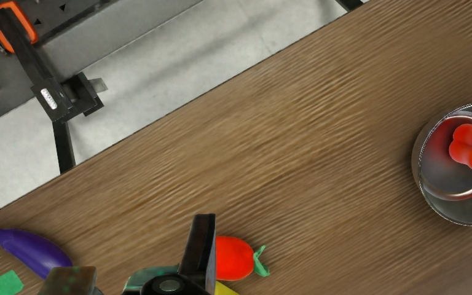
<question>For alignment with the red tomato, how should the TCP move across and up or down in its own frame, in centimeters?</question>
<answer>Shift 4.7 centimeters to the left and 17.7 centimeters down.</answer>
<question>Point (55, 243): does the gripper go up or down in its camera picture to point straight at it?</question>
<answer>It has to go down to point at point (55, 243).</answer>
<question>Based on this wrist cam shot, is the bar clamp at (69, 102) left of where the TCP is now? Yes or no?</question>
<answer>yes</answer>
<question>left/right distance from the fingertips to point (396, 92)
Report lengths in centimeters.</question>
<answer>Best guess: 10.3 centimeters to the right.</answer>
<question>Tell me how far the end effector's fingertips are from point (77, 209). Report lengths in centimeters.</question>
<answer>Approximately 40.6 centimeters.</answer>
<question>Give the horizontal offset in the image from the fingertips to point (55, 243). Report lengths in centimeters.</question>
<answer>23.1 centimeters to the left or so.</answer>
<question>By how much should the gripper move forward to bring its tips level with the bar clamp, in centimeters?</question>
<answer>The bar clamp is 28.3 centimeters ahead.</answer>
<question>how far forward along the tool axis is the red tomato relative to the finger tips
Report lengths in centimeters.</question>
<answer>28.8 centimeters more.</answer>
